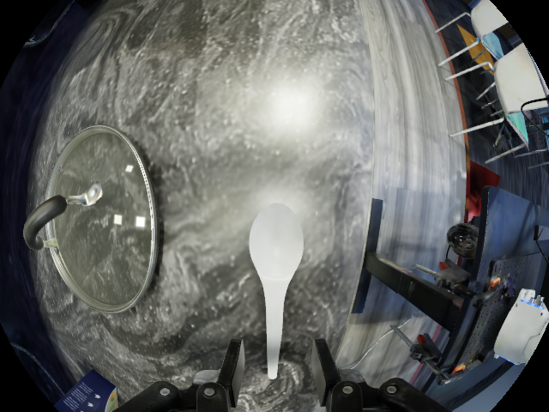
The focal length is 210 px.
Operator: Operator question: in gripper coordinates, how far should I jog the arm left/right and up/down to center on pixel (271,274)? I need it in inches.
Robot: To center pixel (271,274) on the tool axis, the gripper moves 0.1in to the left and 1.6in up.
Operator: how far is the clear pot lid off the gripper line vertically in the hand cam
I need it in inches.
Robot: Looks like 3.1in up.
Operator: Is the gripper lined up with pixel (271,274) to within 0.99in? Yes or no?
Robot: no
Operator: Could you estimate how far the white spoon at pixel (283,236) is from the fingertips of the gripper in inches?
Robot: About 2.8in straight-line.
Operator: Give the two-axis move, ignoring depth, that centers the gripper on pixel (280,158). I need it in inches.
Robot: It needs 0.1in to the right and 4.6in up.
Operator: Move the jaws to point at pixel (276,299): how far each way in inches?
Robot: 0.0in to the left and 0.9in up, then it's aligned.
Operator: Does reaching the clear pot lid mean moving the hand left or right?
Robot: Confirmed: left.
